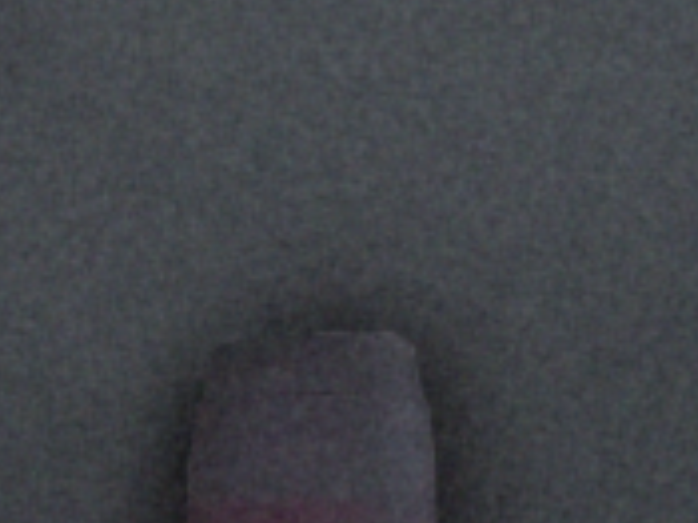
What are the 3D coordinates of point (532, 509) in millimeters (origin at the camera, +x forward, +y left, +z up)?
(89, -19, -25)

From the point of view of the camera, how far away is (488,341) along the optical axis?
0.314 ft

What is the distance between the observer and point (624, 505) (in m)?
0.09

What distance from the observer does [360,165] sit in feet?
0.34

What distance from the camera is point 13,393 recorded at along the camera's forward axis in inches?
4.12

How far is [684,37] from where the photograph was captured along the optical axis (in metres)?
0.10

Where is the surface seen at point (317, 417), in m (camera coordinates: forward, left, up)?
(0.083, 0.003, -0.015)

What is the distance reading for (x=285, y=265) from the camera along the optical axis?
10.3 cm

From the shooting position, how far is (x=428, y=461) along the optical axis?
8.4 cm

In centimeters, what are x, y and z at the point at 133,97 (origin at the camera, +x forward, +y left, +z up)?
(11.4, 2.6, 1.9)

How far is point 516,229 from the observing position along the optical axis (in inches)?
3.89

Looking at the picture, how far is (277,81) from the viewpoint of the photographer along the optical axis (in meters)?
0.11

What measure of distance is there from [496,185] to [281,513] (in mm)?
43
